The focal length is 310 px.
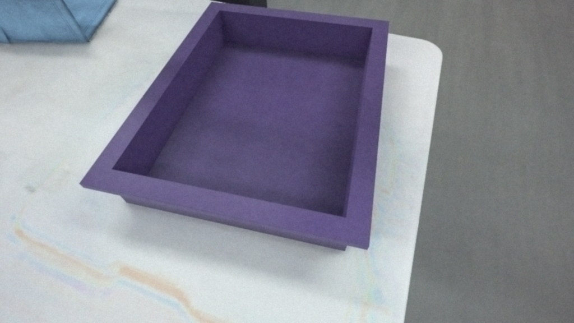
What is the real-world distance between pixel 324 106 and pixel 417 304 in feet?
2.755

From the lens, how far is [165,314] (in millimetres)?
285

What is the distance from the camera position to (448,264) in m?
1.046

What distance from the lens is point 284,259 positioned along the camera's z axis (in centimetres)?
31.2

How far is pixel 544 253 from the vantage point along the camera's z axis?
41.83 inches

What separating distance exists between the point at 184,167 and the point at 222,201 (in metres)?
0.115

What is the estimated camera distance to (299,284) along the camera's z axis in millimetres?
298

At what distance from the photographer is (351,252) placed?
1.033ft

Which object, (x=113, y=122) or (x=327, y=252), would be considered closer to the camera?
(x=327, y=252)

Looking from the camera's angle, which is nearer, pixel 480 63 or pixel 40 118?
pixel 40 118

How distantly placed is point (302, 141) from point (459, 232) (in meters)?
0.974

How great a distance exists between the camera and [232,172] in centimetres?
36.8

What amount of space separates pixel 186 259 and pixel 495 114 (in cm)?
158.5

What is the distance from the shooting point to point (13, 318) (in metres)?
0.285

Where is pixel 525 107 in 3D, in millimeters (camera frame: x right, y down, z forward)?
(1122, -252, 1461)

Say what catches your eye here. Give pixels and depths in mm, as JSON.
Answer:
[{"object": "tub", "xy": [253, 161], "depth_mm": 377}]

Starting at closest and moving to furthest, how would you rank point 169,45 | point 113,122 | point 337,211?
point 337,211
point 113,122
point 169,45

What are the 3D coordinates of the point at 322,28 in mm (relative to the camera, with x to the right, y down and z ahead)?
(53, -197, 460)
